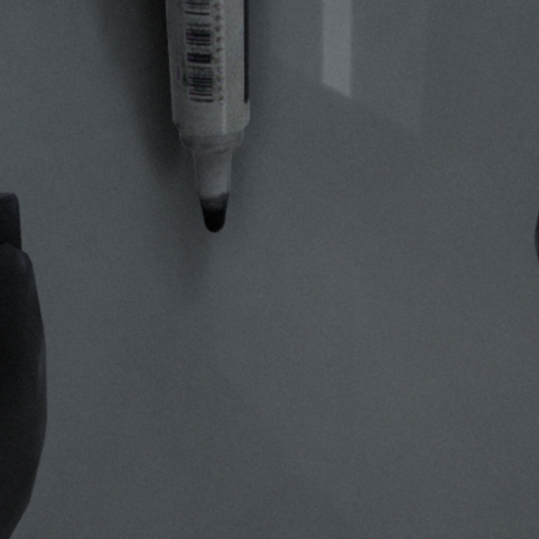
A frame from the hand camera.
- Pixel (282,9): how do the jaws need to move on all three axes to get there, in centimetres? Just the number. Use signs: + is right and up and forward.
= (-0.1, 1.8, 8.7)
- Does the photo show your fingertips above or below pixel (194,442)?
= above
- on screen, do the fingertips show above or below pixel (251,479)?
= above
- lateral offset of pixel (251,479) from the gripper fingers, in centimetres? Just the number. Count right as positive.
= -1.0
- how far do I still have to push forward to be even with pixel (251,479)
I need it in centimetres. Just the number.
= 10.7
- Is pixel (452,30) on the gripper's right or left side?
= right
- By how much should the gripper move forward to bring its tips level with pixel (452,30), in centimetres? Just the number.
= 8.9
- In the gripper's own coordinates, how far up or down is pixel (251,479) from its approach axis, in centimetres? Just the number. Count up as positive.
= -11.1
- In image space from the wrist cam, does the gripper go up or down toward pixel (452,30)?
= up
